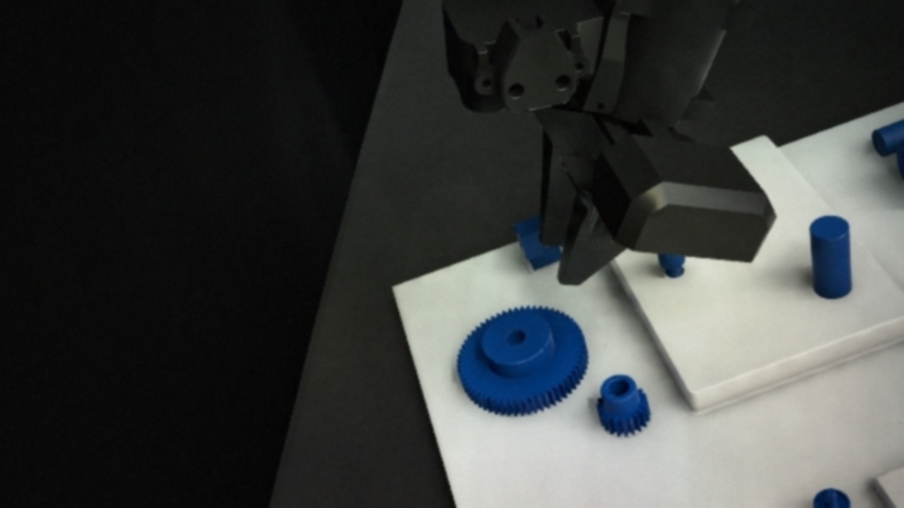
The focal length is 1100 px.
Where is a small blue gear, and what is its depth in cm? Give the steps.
Pixel: (629, 412)
Edge pixels: (616, 375), (628, 434)
Size in the image = sqrt((628 - 616)**2 + (434 - 375)**2) = 60 px
True size ~ 2.6 cm
Depth = focal length * true size / size in the image = 1100 * 2.6 / 60 = 47.7 cm
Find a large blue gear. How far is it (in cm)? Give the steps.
Pixel: (516, 370)
Edge pixels: (463, 385), (584, 336)
Size in the image = sqrt((584 - 463)**2 + (385 - 336)**2) = 131 px
True size ~ 6.2 cm
Depth = focal length * true size / size in the image = 1100 * 6.2 / 131 = 52.1 cm
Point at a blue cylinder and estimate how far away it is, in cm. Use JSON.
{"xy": [824, 251], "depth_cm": 47.7}
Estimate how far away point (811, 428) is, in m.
0.462
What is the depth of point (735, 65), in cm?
67.9
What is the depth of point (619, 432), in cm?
48.4
